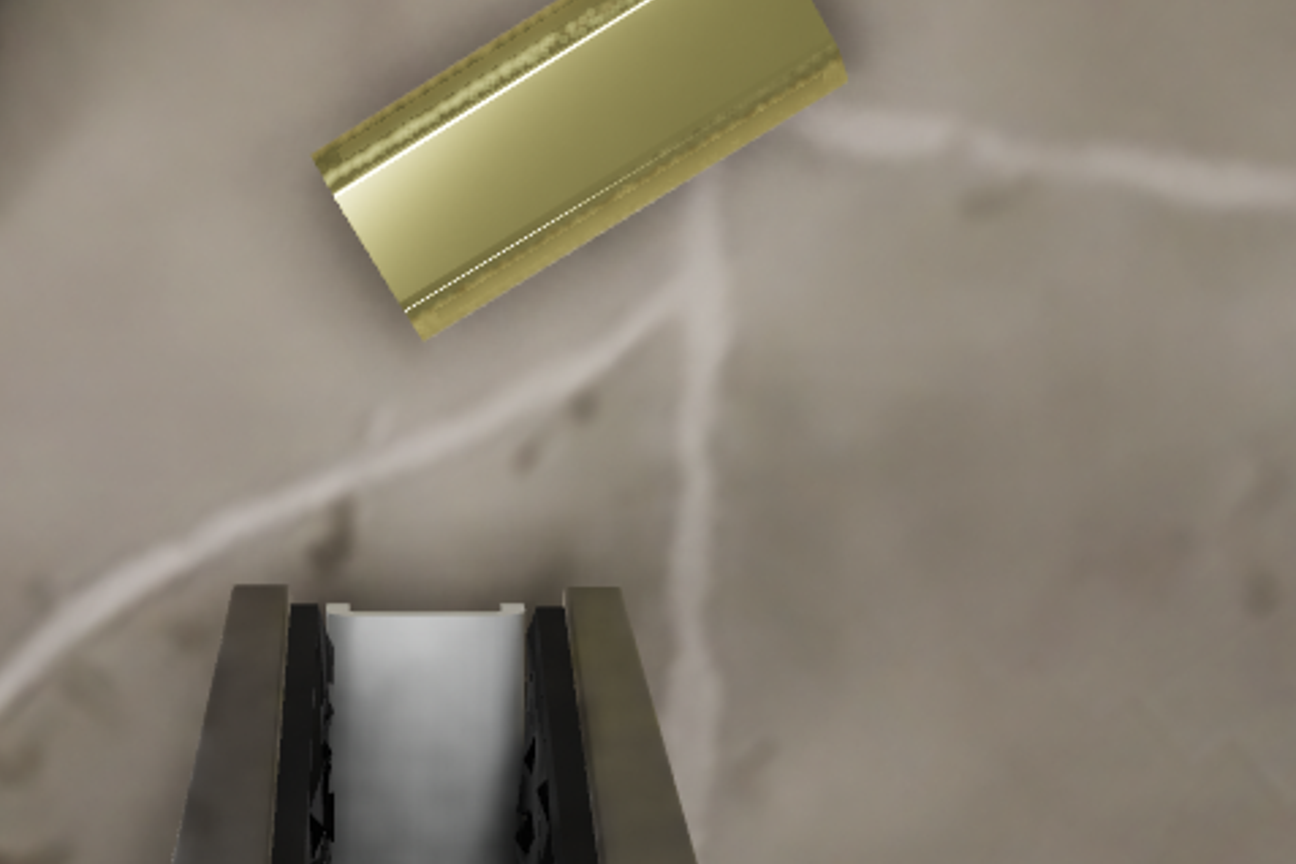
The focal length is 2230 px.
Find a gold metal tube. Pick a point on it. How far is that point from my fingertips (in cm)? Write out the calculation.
Where the fingertips would meet: at (425, 731), depth ≈ 16.0 cm
Gold metal tube: at (734, 63), depth ≈ 16.3 cm
Ahead = object depth − fingertip depth = 16.3 − 16.0 = 0.3 cm
Right of the fingertips ≈ 2.3 cm
Down from the fingertips ≈ -4.9 cm
Distance = √(ahead² + right² + down²) = √(0.3² + 2.3² + (-4.9)²) = 5.4 cm
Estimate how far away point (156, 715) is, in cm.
18.5
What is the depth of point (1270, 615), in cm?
18.3
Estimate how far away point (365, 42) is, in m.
0.17
